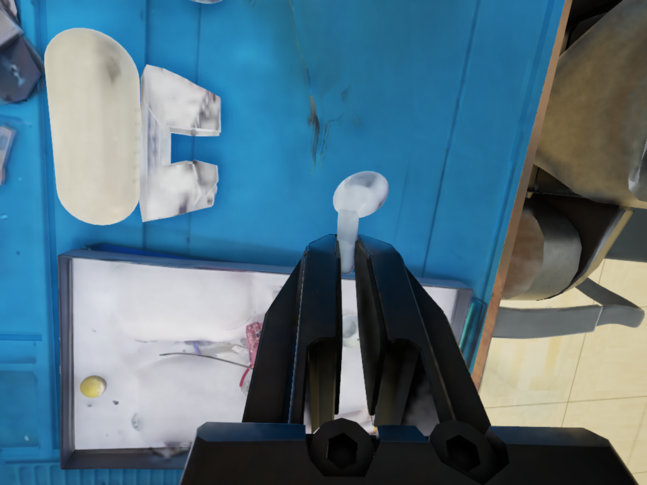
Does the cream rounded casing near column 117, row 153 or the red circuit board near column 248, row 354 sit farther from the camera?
the red circuit board
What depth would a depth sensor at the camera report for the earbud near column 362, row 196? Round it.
approx. 9 cm
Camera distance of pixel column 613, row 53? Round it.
approx. 20 cm
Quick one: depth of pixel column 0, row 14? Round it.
approx. 11 cm
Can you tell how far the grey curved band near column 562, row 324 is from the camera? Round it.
approx. 46 cm
